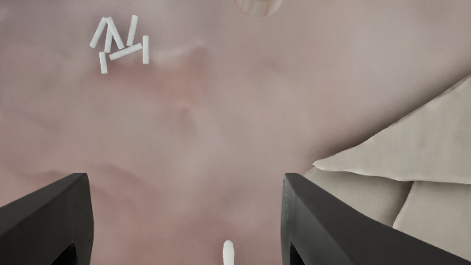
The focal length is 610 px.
Input: Tell me the up/down offset of the white stick at (228, 258) relative to the end effector's line of sight in the wrist image.
Output: down by 3.2 inches
Input: Side offset from my fingertips to the white stick at (228, 258)?
Output: right by 0.4 inches
Input: Tell me the distance from the viewpoint to pixel (375, 173).
Output: 8.7 inches
